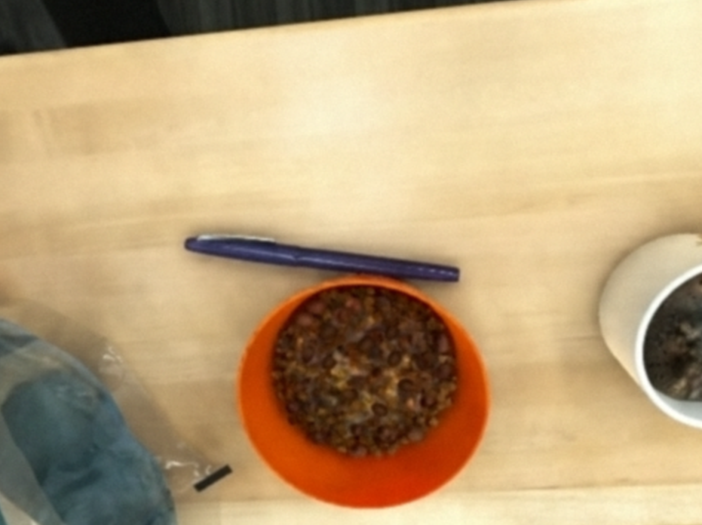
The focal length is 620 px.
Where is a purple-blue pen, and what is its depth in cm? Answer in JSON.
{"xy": [353, 264], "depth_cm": 31.8}
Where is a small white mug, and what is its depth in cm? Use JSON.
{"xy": [671, 258], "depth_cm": 28.2}
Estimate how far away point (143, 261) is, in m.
0.340
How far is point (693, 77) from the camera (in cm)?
29.6
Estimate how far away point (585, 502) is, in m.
0.355
